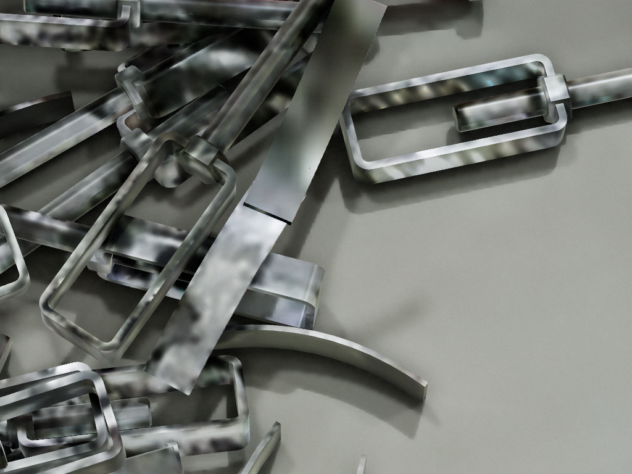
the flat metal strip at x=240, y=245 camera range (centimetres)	78.6
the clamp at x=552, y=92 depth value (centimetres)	82.8
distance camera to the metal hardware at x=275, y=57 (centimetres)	80.0
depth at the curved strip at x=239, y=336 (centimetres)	79.9
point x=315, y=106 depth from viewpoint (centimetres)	80.9
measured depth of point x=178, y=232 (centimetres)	79.1
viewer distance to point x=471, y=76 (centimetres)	83.4
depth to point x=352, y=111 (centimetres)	83.7
